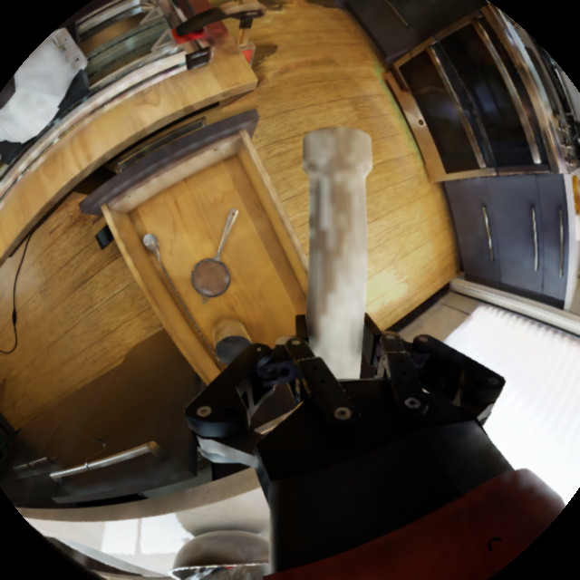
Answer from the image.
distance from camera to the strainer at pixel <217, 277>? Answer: Around 17.2 inches
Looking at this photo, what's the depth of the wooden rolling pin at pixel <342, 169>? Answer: Around 4.4 inches
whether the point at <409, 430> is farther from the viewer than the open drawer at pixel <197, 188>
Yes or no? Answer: No
